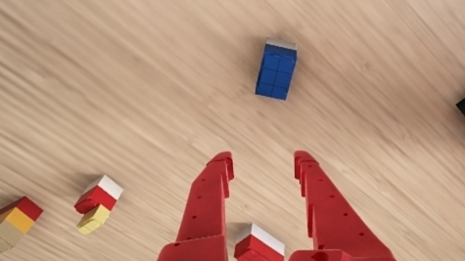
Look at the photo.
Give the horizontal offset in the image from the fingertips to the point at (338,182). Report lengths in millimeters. Right by 43 mm.
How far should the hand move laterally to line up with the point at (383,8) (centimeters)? Right by 6 cm.
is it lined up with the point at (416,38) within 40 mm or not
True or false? False.
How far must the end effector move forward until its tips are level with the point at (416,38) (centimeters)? 4 cm.
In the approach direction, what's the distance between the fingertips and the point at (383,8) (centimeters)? 4 cm.
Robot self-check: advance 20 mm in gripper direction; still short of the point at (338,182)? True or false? True.
